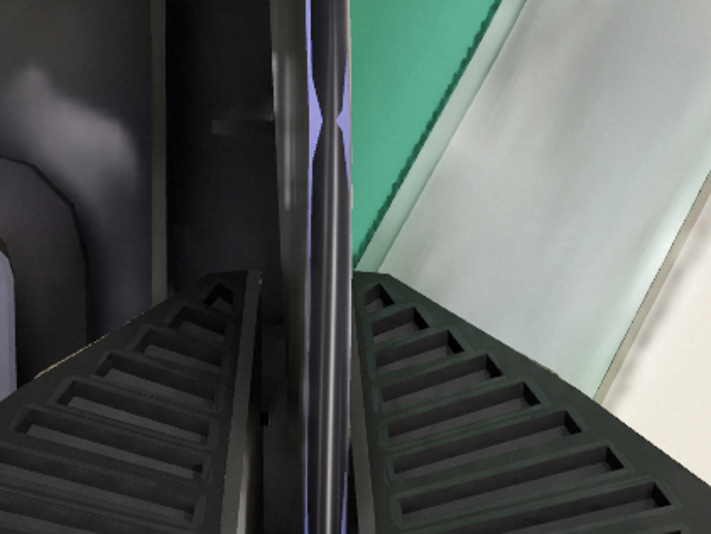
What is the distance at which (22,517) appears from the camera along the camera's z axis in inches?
3.85

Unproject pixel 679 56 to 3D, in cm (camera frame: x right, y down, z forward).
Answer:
(4.8, -3.1, 22.6)

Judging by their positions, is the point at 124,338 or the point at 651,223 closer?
the point at 124,338

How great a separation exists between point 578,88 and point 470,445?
0.424 ft

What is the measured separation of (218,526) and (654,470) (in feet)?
0.098

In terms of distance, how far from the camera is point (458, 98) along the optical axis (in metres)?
0.229

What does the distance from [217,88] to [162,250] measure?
0.061ft

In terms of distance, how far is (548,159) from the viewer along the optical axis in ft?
0.749

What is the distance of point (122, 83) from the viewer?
163mm

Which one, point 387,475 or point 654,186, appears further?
point 654,186

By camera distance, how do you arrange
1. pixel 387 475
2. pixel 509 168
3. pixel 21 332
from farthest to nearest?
pixel 509 168 > pixel 21 332 > pixel 387 475

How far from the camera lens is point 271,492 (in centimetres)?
17.0

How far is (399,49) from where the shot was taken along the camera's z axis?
0.233 meters

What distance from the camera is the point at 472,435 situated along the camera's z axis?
106 millimetres

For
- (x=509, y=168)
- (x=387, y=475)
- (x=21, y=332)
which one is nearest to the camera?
(x=387, y=475)

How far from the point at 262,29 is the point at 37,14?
0.024m

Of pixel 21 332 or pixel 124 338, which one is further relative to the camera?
pixel 21 332

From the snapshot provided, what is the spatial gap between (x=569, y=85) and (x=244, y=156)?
78mm

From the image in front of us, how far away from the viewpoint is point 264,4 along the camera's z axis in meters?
0.161

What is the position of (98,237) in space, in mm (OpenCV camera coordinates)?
(-28, -3, 166)

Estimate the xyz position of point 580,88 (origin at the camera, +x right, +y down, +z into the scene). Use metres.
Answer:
(0.033, -0.026, 0.227)

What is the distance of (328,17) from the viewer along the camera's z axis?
99 millimetres

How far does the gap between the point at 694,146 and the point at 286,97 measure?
0.124 metres
